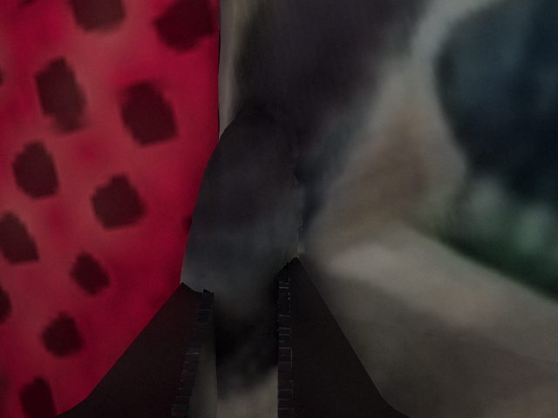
**Say the depth of the spot at (139, 409).**
4.4 cm

**I want to know how far the spot at (265, 304) is from the camera.**
6.4 cm

**How far is the spot at (370, 275) away from the spot at (265, 304)?**
1.3 cm

